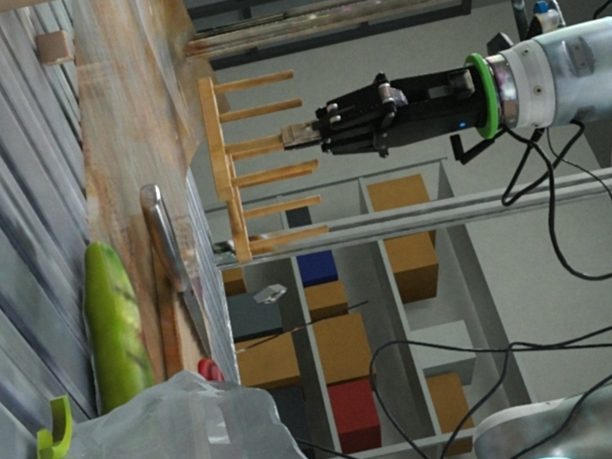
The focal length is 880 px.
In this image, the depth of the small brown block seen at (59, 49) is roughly 0.506 m.
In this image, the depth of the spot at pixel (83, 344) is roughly 0.478 m.
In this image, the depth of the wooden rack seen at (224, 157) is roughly 0.885 m.
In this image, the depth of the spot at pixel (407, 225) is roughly 1.597 m.
